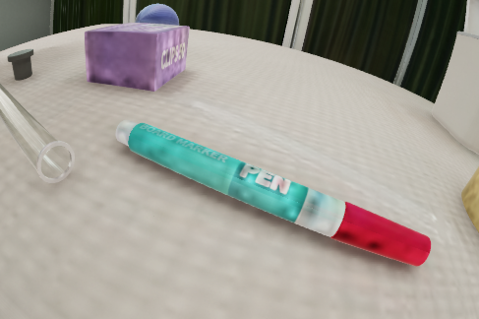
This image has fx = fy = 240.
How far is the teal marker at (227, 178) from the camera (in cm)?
9.3
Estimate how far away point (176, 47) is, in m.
0.18
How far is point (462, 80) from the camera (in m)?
0.22
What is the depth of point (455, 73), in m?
0.24
